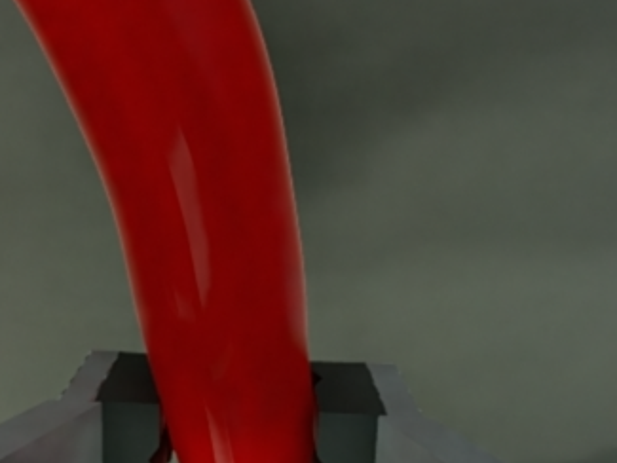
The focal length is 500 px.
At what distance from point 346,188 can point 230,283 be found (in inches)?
2.85

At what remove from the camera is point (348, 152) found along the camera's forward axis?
12.2 centimetres

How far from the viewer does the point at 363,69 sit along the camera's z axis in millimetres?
112

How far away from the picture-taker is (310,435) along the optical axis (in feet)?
0.264

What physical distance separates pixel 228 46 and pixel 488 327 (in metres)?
0.128

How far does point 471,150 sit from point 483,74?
0.060 ft

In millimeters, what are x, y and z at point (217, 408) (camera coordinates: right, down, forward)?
(-12, 22, 67)

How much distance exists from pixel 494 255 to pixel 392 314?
0.102ft

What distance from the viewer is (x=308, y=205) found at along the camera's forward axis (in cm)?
12.7

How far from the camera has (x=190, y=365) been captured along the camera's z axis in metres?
0.063

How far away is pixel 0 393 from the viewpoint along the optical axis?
145 mm

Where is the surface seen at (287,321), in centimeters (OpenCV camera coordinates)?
(-0.3, 1.1, 6.6)

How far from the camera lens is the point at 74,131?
10.9 cm

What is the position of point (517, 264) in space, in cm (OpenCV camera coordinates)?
(5.4, 0.7, 14.4)

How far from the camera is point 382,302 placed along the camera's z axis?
0.476 feet

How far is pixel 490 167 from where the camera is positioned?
129mm
